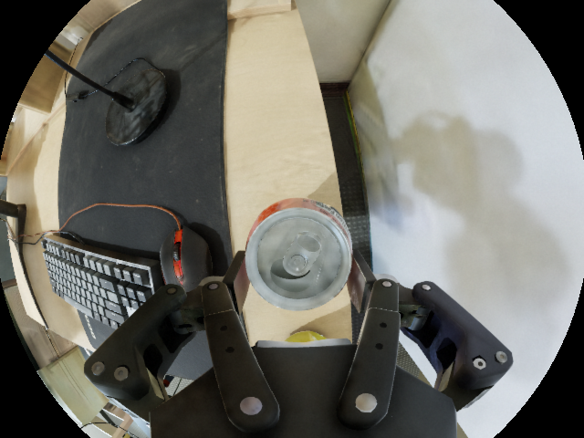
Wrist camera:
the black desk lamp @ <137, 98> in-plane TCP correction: 219 mm to the left; 169 mm up
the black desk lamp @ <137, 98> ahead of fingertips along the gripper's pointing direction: 115 mm
